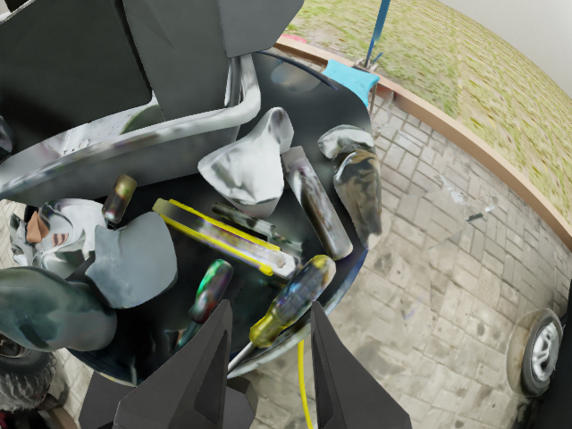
Prompt: Tell me how far into the scene the short dark cylinder @ (123, 197) sits, measured from the camera.
Response: ~8.3 inches

Prompt: distance the grey rag @ (121, 270) and the spot at (129, 5)
Response: ~8.7 inches

Prompt: depth of the black wheel @ (541, 331)
Response: ~31.7 inches

Prompt: Can you tell me which is farther away, the spot at (276, 91) or the box cutter @ (256, 248)?
Response: The spot at (276, 91)

Prompt: What distance is the grey rag @ (121, 270) from the camera at?
Response: ~7.3 inches

Prompt: distance camera the camouflage rag @ (365, 207)
Response: ~10.4 inches

Prompt: Which is nearer to us in this shot, the spot at (206, 164) or the spot at (473, 165)?
Response: The spot at (206, 164)

